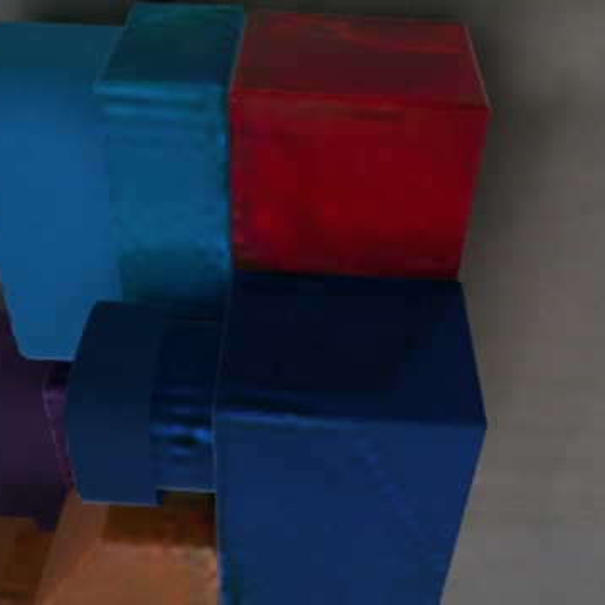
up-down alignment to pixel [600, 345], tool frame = Down 10 millimeters
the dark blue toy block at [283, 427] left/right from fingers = Left 6 millimeters
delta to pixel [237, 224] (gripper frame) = Left 14 millimeters, up 28 millimeters, forward 48 millimeters
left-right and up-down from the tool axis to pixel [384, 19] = Right 10 millimeters, up 59 millimeters
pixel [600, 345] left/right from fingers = Right 64 millimeters
